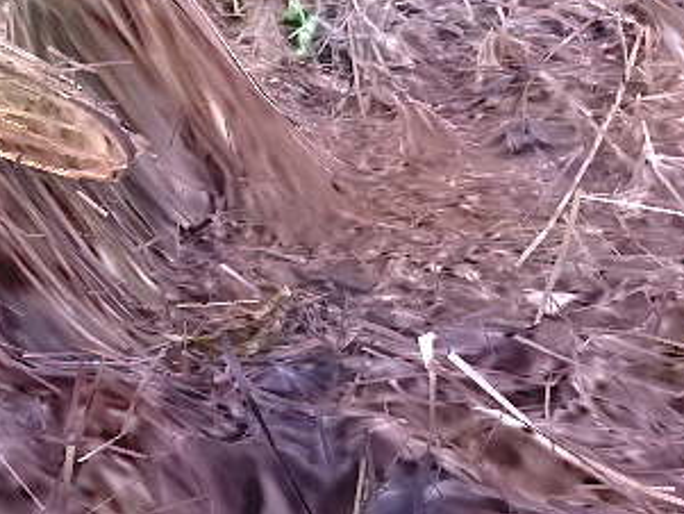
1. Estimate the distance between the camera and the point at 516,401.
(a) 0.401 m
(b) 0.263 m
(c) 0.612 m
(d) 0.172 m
a
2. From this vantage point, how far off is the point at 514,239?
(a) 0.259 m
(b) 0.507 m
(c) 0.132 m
b
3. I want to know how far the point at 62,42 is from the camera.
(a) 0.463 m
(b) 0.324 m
a
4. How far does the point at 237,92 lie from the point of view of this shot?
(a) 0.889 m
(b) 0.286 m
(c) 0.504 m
c
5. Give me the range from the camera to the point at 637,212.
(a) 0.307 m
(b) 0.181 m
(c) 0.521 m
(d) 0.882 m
c
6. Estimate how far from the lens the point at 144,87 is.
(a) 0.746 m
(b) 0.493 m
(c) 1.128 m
b
